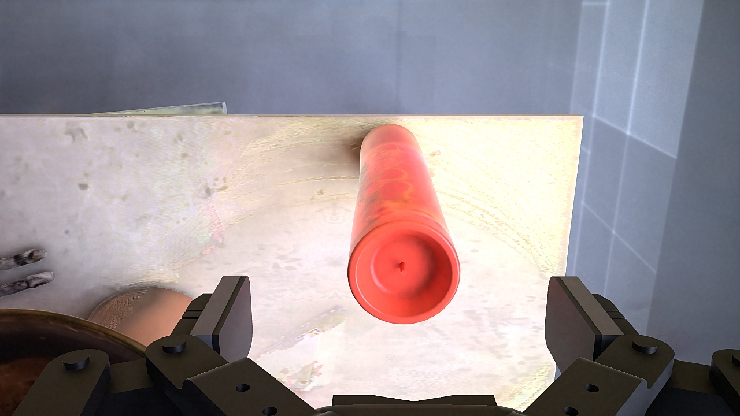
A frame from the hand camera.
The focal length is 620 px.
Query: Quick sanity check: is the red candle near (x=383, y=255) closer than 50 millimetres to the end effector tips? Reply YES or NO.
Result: YES
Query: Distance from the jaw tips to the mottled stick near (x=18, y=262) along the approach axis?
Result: 22 centimetres
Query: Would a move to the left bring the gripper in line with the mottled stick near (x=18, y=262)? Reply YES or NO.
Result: YES
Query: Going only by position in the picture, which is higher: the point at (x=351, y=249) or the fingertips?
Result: the point at (x=351, y=249)
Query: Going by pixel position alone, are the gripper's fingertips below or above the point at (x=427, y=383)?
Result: above
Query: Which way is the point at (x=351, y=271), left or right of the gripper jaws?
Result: left
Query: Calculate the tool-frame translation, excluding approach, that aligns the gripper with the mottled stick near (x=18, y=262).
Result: 24 centimetres left, 8 centimetres down
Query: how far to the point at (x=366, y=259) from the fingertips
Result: 3 centimetres
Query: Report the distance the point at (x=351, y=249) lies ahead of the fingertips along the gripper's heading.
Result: 3 centimetres
